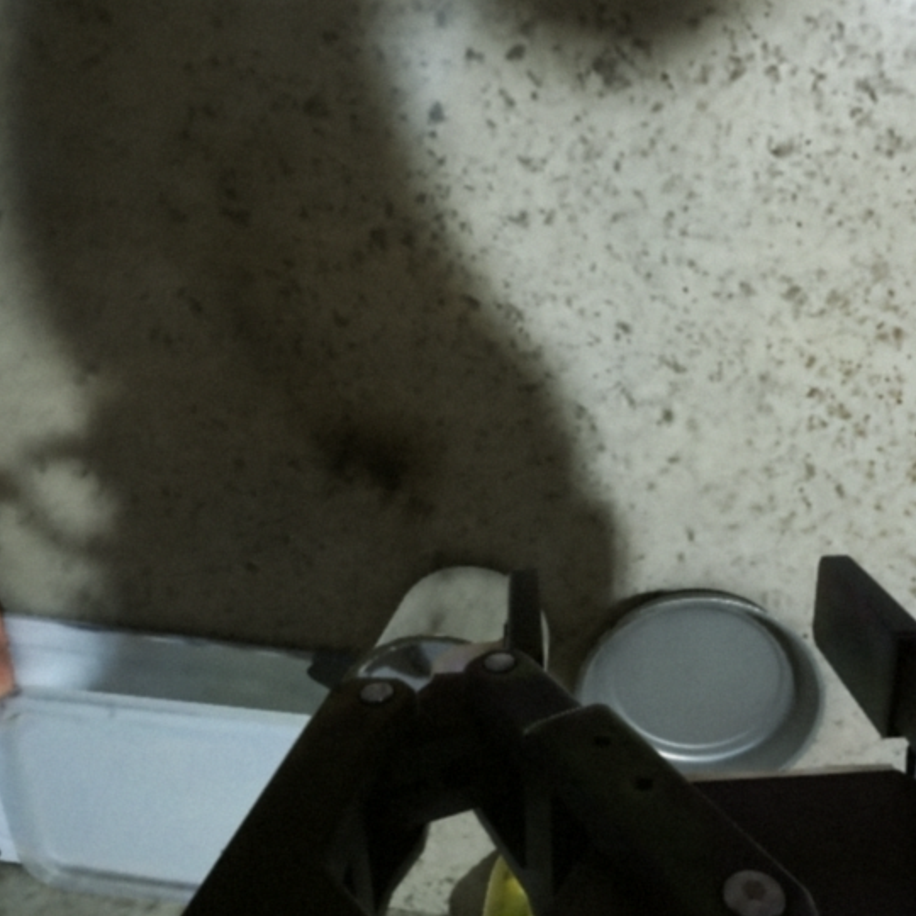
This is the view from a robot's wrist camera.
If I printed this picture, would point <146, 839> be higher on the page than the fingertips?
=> no
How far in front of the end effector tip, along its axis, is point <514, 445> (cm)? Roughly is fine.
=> approximately 23 cm
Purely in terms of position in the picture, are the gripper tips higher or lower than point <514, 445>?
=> lower
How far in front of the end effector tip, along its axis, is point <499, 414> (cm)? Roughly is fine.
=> approximately 23 cm
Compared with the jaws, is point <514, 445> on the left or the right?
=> left
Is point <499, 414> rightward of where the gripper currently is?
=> no
